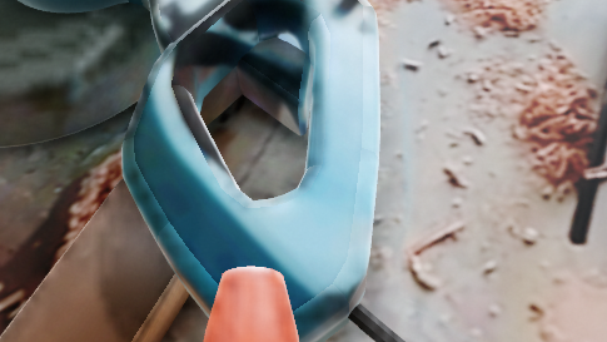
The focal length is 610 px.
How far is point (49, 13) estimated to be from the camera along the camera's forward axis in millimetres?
314

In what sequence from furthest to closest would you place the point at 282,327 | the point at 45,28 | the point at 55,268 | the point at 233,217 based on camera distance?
the point at 45,28, the point at 55,268, the point at 233,217, the point at 282,327

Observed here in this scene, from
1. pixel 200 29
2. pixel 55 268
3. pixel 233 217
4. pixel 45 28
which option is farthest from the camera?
pixel 45 28

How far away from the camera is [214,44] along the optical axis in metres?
0.273

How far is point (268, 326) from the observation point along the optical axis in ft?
0.397

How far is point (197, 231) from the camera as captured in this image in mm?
212

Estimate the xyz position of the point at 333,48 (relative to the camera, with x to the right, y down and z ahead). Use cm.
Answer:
(1.3, -5.2, 26.3)

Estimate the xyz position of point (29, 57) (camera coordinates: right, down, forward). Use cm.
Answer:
(-13.3, -5.5, 29.6)

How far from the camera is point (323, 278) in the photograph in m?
0.199

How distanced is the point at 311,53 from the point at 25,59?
0.453 ft

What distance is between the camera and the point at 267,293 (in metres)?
0.126

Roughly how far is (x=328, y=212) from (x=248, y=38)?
0.370 feet

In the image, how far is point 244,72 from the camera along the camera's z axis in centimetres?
29.1

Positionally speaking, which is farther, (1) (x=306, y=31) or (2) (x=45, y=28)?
(2) (x=45, y=28)

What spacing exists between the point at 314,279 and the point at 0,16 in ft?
0.744

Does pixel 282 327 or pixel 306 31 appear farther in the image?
pixel 306 31

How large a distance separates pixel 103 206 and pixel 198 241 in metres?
0.069

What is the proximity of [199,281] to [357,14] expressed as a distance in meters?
0.141

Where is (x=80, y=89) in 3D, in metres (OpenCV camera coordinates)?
(-0.107, -0.039, 0.293)

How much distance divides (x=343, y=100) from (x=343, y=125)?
0.013 metres

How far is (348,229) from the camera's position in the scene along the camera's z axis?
210 millimetres

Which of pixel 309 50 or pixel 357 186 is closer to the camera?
pixel 357 186

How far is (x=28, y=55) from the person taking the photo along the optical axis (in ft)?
0.971
